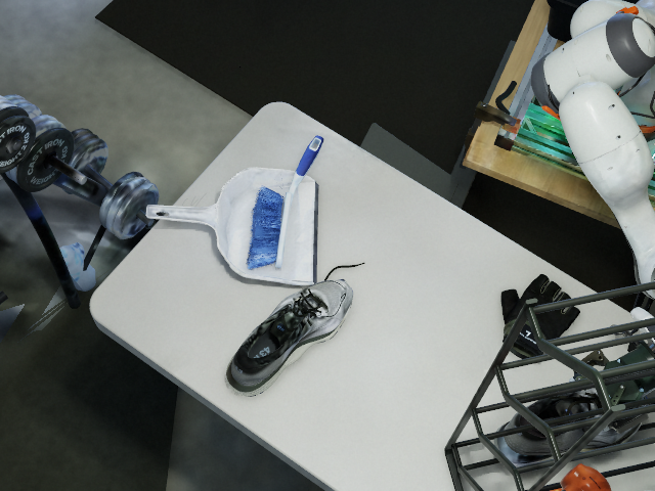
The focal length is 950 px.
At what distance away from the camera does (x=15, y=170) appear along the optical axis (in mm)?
1943

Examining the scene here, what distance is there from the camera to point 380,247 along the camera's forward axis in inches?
73.77

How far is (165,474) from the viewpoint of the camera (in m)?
2.494

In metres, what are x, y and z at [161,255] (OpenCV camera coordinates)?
(-0.323, 0.019, 1.843)

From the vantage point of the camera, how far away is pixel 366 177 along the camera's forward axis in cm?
194.5

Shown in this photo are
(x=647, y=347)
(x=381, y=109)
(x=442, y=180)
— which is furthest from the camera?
(x=381, y=109)

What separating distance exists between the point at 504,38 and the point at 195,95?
3.478 feet

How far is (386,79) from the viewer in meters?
3.122

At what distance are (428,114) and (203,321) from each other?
4.952 feet

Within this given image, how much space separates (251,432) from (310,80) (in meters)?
1.658

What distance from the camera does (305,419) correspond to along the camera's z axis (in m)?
1.708

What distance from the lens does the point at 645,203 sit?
1.618m

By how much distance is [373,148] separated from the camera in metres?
2.888

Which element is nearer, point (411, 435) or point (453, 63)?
point (411, 435)

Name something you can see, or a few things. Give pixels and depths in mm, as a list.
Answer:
- grey shoe (280, 337): 1693 mm
- black rack (534, 421): 1170 mm

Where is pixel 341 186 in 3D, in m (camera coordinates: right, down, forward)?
(0.028, -0.120, 1.932)

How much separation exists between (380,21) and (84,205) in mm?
1176

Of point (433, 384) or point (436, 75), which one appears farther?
point (436, 75)
